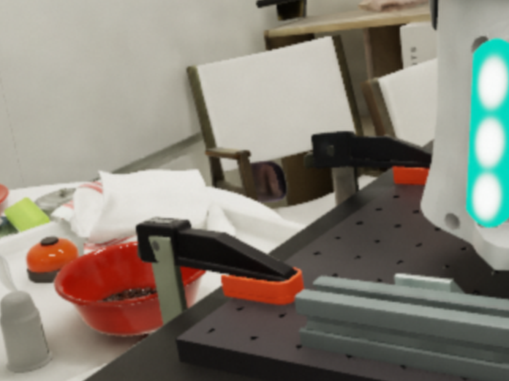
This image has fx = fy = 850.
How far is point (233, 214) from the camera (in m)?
1.098
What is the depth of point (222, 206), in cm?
112.3
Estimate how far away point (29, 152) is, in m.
1.954
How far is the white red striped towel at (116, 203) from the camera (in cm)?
115.3
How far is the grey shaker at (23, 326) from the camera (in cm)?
79.8
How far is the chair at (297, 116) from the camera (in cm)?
246.4
